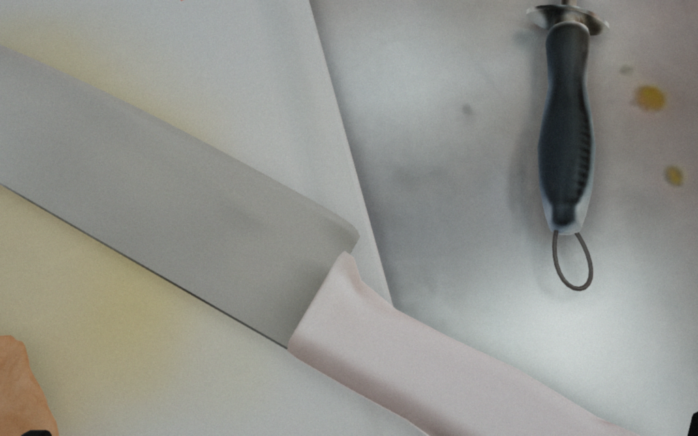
Along the viewing direction, how far away is the knife sharpening steel at pixel x=561, y=129?
30.1 centimetres.
How far would I have to move to get from the knife sharpening steel at pixel x=561, y=129 to pixel x=84, y=41 in a straight line?
18.4 centimetres.
Distance from camera to pixel x=65, y=146: does it exceed 39 centimetres? True or false?
False.
